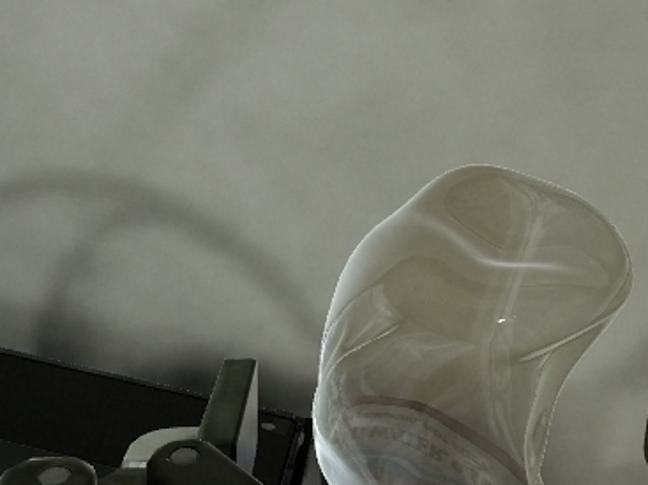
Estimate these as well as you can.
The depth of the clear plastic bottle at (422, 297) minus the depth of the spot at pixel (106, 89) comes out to -0.047 m.
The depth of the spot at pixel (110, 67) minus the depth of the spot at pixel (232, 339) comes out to -0.045 m.
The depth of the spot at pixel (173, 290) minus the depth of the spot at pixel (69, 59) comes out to 0.037 m.
